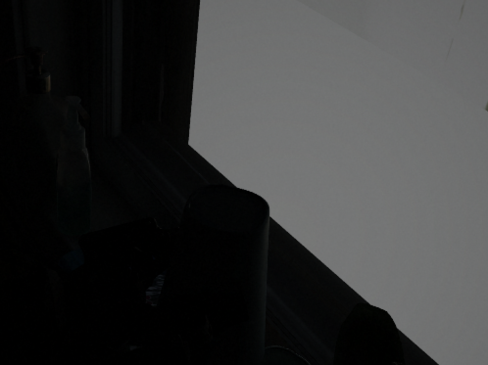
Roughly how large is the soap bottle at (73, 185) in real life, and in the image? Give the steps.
True size ≈ 10.6 cm
Endpoints: (73, 151), (73, 234)
Size in pixels = 234 - 151 = 83 px
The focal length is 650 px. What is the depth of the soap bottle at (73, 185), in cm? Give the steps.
Distance = focal length × true size / size in pixels = 650 × 10.6 / 83 = 83.0 cm
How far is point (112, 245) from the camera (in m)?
0.503
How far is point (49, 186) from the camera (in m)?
0.839
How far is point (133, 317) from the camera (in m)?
0.417
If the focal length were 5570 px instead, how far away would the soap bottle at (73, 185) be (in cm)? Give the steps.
Distance = focal length × true size / size in pixels = 5570 × 10.6 / 83 = 711.3 cm
